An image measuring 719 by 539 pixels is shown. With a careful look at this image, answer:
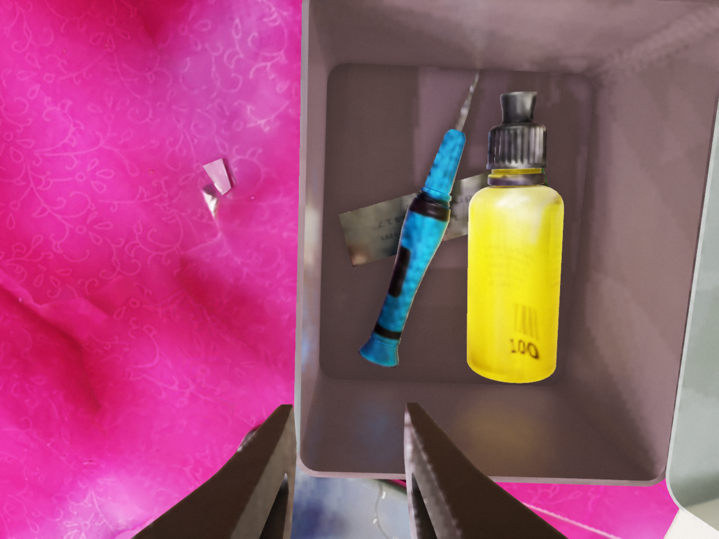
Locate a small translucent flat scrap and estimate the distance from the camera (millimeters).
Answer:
(215, 167), 214 millimeters

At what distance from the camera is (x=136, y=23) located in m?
0.207

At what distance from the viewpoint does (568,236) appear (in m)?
0.218

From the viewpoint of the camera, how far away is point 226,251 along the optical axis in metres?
0.221

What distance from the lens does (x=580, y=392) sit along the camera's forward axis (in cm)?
21.1

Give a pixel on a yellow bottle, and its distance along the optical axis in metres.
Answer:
(529, 241), 0.178 metres

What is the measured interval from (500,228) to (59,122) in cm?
18.5

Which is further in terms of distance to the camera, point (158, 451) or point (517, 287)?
point (158, 451)

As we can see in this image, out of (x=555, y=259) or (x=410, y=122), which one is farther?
(x=410, y=122)

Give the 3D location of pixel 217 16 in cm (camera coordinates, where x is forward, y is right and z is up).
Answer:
(20.7, -5.8, 10.3)

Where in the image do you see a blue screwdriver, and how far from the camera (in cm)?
(433, 223), 19.4 cm

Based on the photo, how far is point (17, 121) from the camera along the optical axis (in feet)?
0.697

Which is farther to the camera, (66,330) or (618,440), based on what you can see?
(66,330)

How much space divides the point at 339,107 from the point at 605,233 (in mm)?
117

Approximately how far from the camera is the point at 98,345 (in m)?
0.227

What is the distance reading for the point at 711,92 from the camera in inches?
5.60

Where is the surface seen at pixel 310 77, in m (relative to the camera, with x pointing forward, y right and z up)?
(0.147, -0.014, 0.056)

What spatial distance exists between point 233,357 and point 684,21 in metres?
0.205

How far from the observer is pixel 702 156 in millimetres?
145
